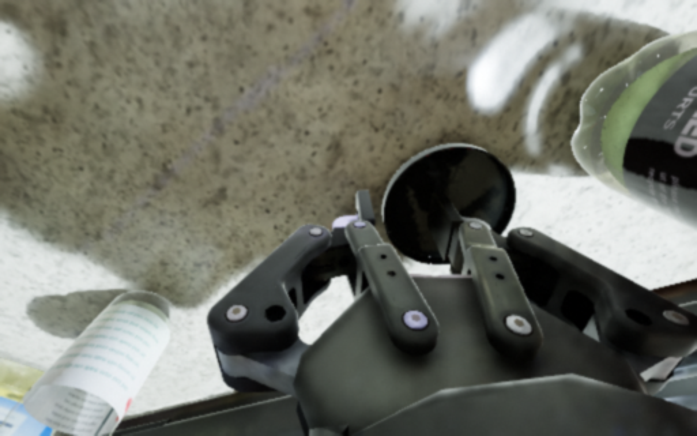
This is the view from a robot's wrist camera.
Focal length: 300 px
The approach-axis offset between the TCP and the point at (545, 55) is 1 cm.
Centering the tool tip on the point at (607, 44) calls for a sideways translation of 10 cm to the right.
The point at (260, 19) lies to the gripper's left.
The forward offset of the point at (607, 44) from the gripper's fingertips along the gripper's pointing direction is 1 cm.
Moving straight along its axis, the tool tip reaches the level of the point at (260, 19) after 1 cm.
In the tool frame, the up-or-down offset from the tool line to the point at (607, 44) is 8 cm up.
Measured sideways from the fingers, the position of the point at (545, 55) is 7 cm to the right.
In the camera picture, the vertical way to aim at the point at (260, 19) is up.
